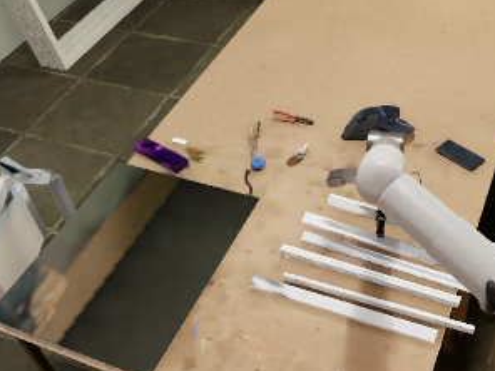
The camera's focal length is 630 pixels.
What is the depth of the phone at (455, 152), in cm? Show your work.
Actual span ≈ 13.8 cm
Endpoints: (441, 145), (479, 166)
Apparent span = √((479 - 441)² + (166 - 145)²) = 43 px
Depth = focal length × actual span / apparent span = 630 × 13.8 / 43 = 202.2 cm
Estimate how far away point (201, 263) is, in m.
1.750
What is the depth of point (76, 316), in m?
1.664
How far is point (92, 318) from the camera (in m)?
1.655
